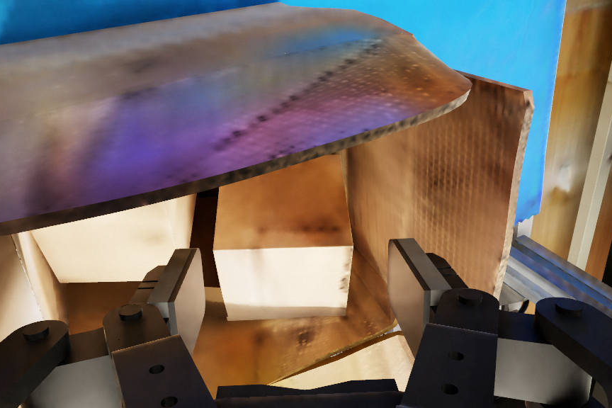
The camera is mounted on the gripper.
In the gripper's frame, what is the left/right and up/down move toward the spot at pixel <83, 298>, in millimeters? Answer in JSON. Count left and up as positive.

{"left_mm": 88, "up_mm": -36}

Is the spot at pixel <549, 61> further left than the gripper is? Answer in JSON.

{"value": false}

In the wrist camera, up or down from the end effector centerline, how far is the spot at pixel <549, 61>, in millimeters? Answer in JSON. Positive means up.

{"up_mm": 58}

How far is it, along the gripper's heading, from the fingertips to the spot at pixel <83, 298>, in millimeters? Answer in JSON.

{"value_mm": 54}

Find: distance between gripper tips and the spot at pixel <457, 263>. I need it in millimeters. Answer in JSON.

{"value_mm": 53}

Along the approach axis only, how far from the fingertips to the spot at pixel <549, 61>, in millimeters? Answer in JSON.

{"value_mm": 214}

